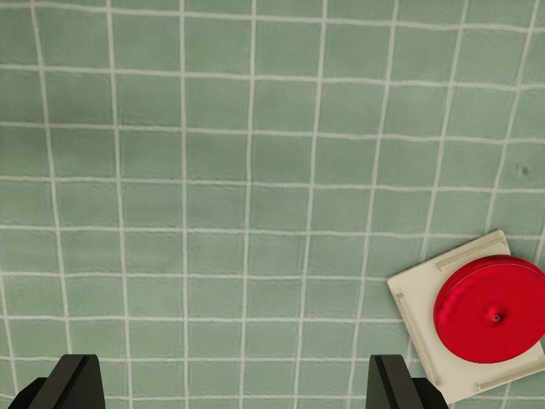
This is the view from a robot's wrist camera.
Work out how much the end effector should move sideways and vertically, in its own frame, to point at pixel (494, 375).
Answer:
In the gripper's frame, pointing the fingers straight at pixel (494, 375) calls for a shift of 20.5 cm right and 20.4 cm down.
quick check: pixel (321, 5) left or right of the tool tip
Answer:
Right, that's it.
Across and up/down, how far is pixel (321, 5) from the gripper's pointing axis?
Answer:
The sideways and vertical offset from the gripper's axis to pixel (321, 5) is 4.3 cm right and 9.7 cm up.
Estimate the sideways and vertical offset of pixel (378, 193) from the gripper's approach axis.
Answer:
It's 9.1 cm right and 3.7 cm down in the gripper's frame.
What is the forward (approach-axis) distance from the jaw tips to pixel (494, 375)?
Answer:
24.9 cm in the pointing direction.
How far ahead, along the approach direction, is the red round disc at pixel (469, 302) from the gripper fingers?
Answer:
Something like 23.7 cm.
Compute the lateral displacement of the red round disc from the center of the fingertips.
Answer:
Approximately 16.6 cm right.
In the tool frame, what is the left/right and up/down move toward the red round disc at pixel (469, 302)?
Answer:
Shift 16.6 cm right and 12.2 cm down.
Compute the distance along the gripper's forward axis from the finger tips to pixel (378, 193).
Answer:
It's 25.3 cm.
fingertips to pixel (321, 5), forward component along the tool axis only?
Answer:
About 25.4 cm along the axis.
